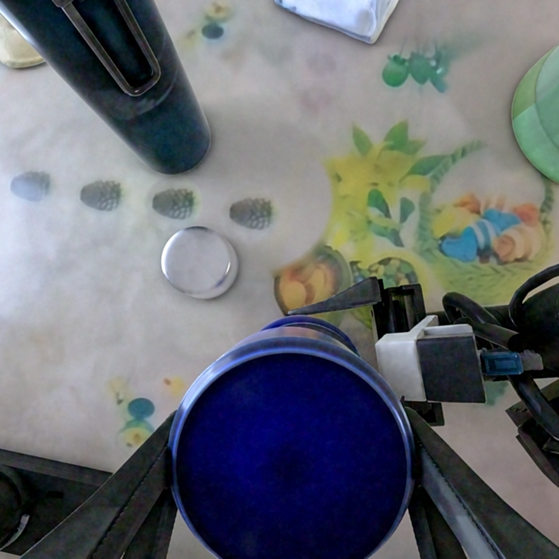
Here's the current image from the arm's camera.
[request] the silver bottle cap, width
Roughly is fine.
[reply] Somewhere near 3 inches.
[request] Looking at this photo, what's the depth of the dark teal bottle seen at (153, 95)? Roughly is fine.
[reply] Somewhere near 9 inches.
